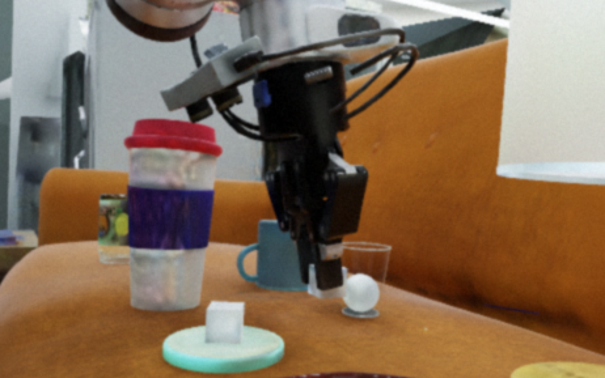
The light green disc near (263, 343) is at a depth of 0.363 meters.
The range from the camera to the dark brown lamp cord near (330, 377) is 0.274 meters.
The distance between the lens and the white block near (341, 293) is 0.428 meters.
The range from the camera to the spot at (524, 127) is 0.222 meters.
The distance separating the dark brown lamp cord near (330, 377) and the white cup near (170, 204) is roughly 0.266 meters.
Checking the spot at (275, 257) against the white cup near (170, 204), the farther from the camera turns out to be the spot at (275, 257).
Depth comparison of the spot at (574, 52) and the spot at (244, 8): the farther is the spot at (244, 8).
